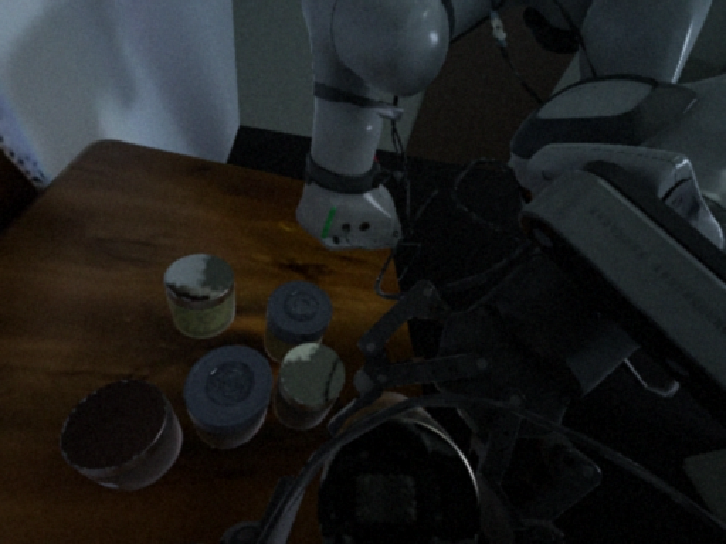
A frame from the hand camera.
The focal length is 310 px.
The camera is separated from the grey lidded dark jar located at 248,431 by 12.7 inches.
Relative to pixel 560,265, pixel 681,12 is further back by 6.4 inches.
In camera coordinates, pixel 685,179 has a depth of 5.0 inches.
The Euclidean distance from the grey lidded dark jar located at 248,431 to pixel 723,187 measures 15.8 inches.
